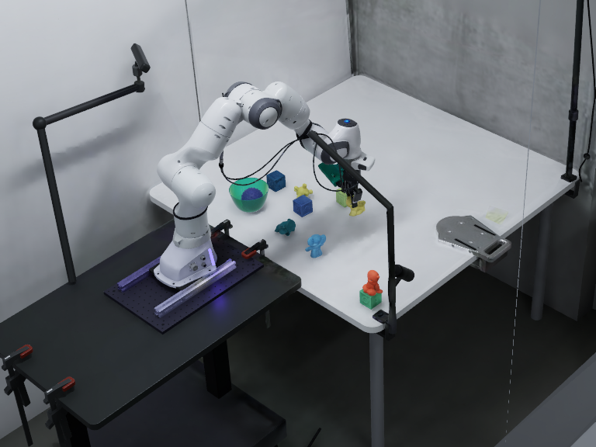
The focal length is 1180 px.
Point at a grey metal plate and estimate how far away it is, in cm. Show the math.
Pixel: (494, 250)
Edges: (439, 220), (500, 260)
Apparent size = √((500 - 439)² + (260 - 220)²) = 73 px
Physical size ≈ 27.0 cm
Depth = focal length × physical size / apparent size = 1180 × 27.0 / 73 = 436.4 cm
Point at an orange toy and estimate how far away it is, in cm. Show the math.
Pixel: (374, 288)
Edges: (368, 271), (373, 295)
Apparent size = √((373 - 368)² + (295 - 271)²) = 25 px
Physical size ≈ 8.5 cm
Depth = focal length × physical size / apparent size = 1180 × 8.5 / 25 = 401.2 cm
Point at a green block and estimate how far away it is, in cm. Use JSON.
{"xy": [368, 300], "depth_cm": 397.5}
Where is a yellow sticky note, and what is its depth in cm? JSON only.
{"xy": [493, 215], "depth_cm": 437.6}
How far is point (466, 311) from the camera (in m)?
5.065
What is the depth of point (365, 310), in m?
3.988
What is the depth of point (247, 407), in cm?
439.0
